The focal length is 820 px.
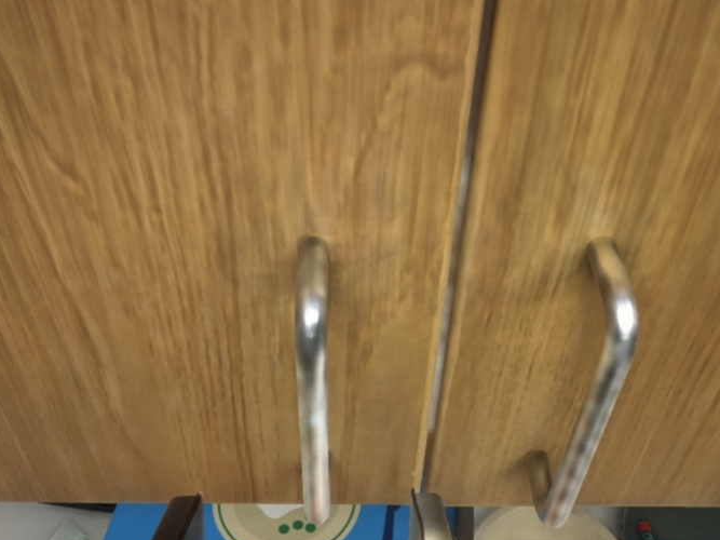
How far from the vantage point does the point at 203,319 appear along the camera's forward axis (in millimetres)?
240

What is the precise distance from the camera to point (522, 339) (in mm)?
249

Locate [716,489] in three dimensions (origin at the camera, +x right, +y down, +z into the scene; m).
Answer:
(0.135, 0.083, 0.312)

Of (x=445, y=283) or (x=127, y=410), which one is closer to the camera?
(x=445, y=283)

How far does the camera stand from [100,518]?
0.851 meters

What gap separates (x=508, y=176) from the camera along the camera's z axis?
0.205m

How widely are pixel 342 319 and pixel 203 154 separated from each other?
0.225 feet

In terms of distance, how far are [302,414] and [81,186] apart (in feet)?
0.272

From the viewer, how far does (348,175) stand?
203 mm

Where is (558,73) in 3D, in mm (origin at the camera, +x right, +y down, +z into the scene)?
(45, -44, 185)

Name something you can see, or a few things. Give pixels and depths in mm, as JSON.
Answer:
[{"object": "small translucent square", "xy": [64, 538], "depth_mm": 831}]

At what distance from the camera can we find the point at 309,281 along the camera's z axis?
0.204m

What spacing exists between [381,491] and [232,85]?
0.596 feet

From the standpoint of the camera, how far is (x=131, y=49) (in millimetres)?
177

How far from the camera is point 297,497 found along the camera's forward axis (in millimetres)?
313

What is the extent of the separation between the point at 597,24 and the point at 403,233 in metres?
0.071

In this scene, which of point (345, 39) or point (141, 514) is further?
point (141, 514)

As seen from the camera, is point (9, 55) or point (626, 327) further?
point (626, 327)
